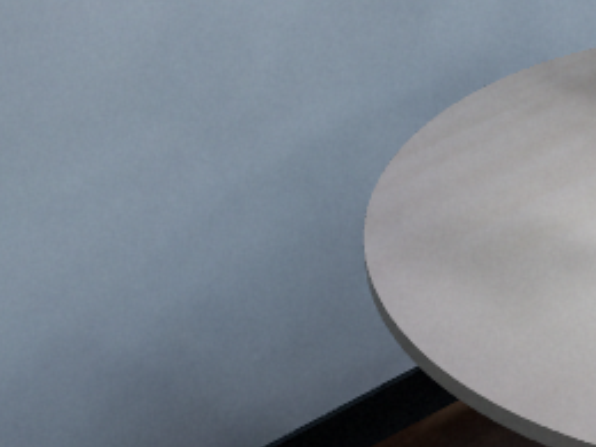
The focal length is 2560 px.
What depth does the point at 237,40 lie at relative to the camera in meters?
3.45

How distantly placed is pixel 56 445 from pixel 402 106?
0.70 metres

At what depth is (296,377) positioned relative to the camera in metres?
3.79

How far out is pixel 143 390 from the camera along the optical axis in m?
3.59

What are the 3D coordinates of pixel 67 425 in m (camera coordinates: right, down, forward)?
(-0.314, 0.276, 3.525)

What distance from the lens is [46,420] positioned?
3497 millimetres

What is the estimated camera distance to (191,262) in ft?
11.67

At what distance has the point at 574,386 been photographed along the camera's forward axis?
8.973 ft

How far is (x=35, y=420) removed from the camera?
348.3 centimetres

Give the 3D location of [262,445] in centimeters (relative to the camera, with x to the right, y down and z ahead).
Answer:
(-5.2, 32.9, 379.5)

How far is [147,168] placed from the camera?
3438mm

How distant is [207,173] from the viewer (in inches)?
138.23

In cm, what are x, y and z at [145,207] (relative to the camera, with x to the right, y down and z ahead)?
(-20.5, -2.2, 346.2)
